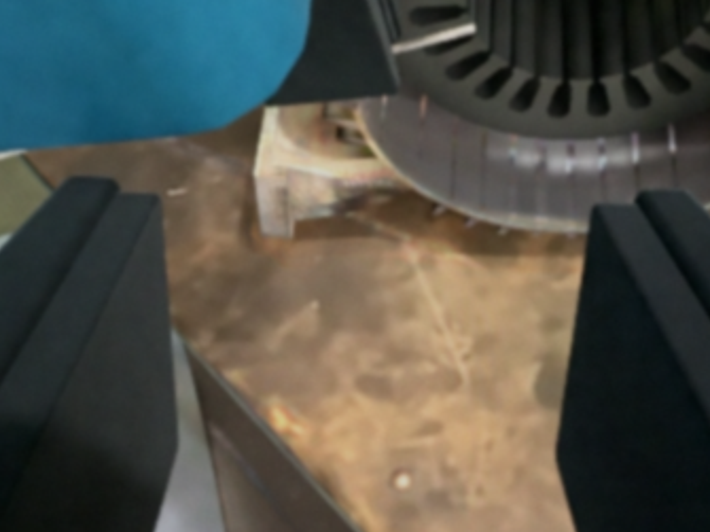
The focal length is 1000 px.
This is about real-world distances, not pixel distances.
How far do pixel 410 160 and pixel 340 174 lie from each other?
0.024 m

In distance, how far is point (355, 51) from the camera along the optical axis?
16.1cm

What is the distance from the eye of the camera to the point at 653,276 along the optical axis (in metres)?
0.060

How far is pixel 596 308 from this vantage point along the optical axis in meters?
0.069

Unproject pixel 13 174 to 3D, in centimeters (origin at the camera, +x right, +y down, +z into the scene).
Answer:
(-54.6, -14.4, 160.2)

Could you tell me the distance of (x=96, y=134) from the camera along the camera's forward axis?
7.1cm

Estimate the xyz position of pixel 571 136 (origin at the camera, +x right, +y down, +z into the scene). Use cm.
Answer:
(7.5, -4.4, 35.4)

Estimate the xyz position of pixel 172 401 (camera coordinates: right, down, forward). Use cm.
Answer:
(-1.4, 1.1, 7.7)

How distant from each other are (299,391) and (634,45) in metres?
0.160

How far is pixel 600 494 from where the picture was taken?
0.066 metres

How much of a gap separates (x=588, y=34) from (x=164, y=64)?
0.980ft

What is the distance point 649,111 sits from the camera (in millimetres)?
341

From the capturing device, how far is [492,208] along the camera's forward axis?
33.6 cm

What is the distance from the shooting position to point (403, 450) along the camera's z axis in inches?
13.23

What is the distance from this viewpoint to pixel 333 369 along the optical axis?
0.353 metres
